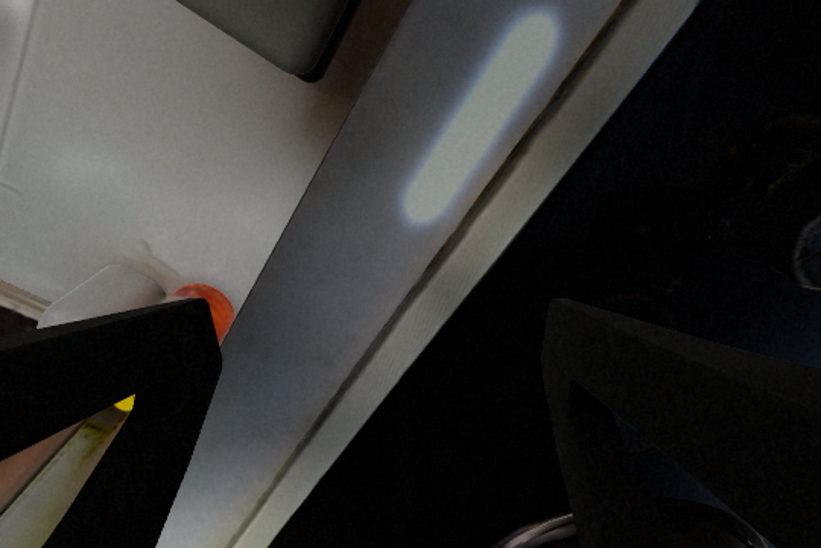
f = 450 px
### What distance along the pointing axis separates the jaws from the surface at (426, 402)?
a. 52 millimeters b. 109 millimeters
b

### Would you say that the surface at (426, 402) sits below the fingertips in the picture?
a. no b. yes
b

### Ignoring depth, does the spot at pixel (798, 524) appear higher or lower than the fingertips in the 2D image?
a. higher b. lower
b

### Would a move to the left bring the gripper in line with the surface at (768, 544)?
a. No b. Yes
a

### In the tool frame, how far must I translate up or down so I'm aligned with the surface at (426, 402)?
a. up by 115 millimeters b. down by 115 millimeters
b

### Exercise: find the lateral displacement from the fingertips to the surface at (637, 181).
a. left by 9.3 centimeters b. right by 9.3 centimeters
b

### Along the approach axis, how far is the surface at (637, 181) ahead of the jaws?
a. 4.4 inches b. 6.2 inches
a

